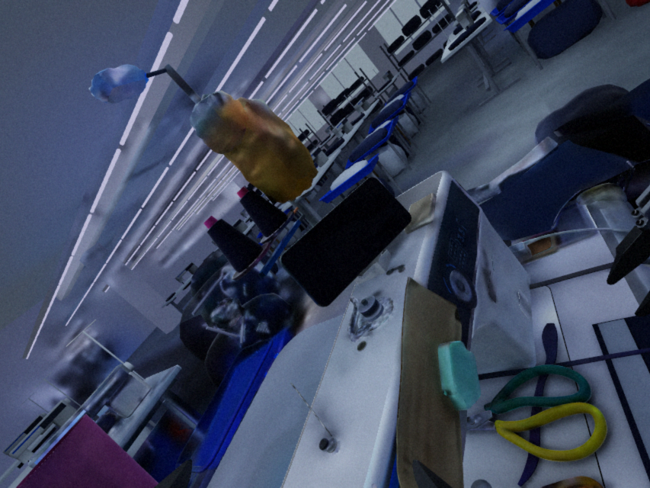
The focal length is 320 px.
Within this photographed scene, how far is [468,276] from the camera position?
37.7 cm

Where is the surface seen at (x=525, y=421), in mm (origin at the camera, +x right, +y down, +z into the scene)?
(217, 193, 373)

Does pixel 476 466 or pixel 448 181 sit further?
pixel 448 181

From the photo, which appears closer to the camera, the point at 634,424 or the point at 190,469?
the point at 190,469

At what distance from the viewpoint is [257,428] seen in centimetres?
78.1

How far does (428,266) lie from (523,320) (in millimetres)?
204

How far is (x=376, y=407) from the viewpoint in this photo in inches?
9.31

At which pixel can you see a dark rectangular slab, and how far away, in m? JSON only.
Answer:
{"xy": [323, 280], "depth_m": 0.353}

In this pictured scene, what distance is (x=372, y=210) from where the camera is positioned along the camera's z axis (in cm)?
39.1

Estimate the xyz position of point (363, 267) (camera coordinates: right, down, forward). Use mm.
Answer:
(42, 26, 369)

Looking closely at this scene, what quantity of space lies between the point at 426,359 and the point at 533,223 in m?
0.441

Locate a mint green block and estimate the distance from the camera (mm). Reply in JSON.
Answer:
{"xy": [456, 388], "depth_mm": 257}

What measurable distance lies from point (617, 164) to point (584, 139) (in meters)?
0.219

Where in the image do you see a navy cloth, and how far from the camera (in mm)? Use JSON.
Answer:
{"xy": [534, 209], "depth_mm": 621}

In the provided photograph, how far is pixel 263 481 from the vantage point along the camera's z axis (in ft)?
2.072

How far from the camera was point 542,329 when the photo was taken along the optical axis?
45.4 centimetres

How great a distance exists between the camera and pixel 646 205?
1.035 ft

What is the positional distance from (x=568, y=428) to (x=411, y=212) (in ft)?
0.913

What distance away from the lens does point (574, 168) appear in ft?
2.120

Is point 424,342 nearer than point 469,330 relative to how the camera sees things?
Yes
